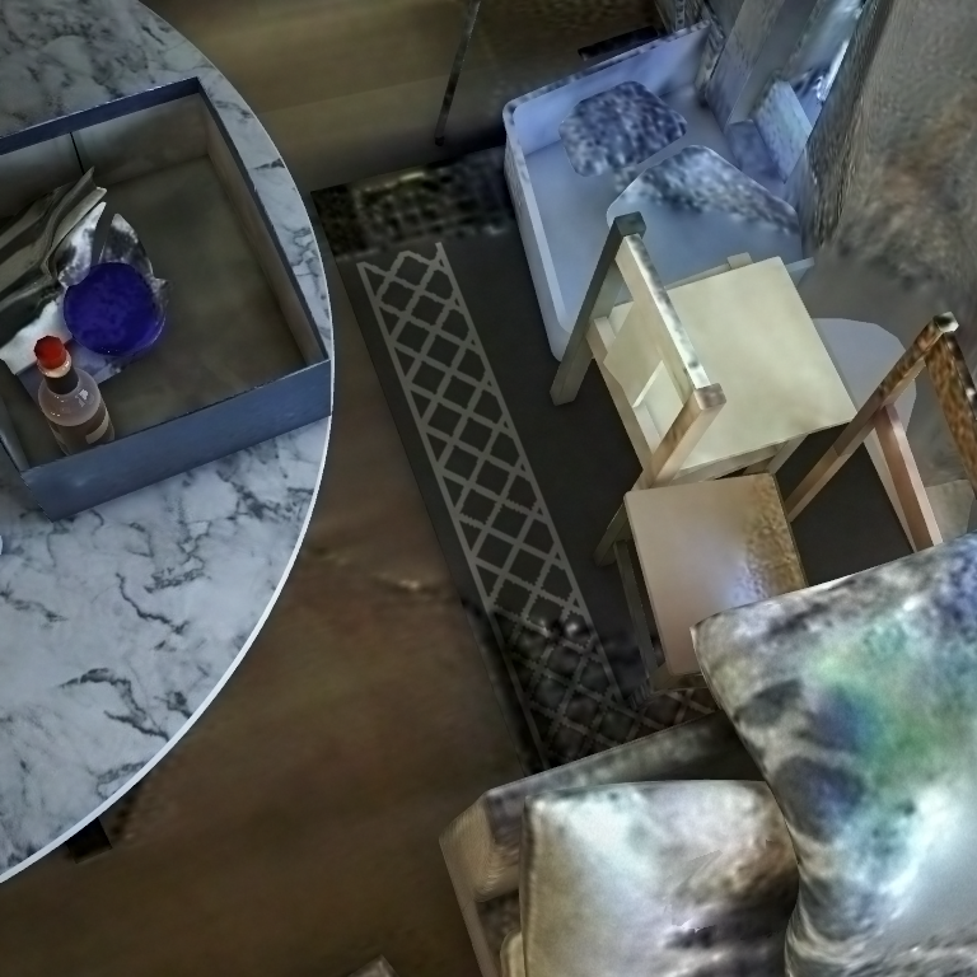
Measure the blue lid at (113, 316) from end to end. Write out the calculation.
Actual size ≈ 8.2 cm
Endpoints: (85, 277), (139, 352)
Apparent size = sqrt((139 - 85)^2 + (352 - 277)^2) = 92 px
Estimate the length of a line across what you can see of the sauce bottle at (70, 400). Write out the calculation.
Actual size ≈ 4.7 cm
Endpoints: (43, 411), (99, 390)
Apparent size = sqrt((99 - 43)^2 + (411 - 390)^2) = 60 px
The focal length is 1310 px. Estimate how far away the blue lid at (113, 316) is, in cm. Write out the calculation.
Depth = focal length * actual size / apparent size = 1310 * 8.2 / 92 = 116.8 cm
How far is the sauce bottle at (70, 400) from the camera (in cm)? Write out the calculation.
Depth = focal length * actual size / apparent size = 1310 * 4.7 / 60 = 102.6 cm
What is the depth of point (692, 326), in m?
1.815
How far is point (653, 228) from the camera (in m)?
2.075
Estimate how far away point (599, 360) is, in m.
1.811
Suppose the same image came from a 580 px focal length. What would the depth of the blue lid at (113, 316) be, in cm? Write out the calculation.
Depth = focal length * actual size / apparent size = 580 * 8.2 / 92 = 51.7 cm
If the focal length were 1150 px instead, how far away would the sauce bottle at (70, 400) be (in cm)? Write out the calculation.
Depth = focal length * actual size / apparent size = 1150 * 4.7 / 60 = 90.1 cm
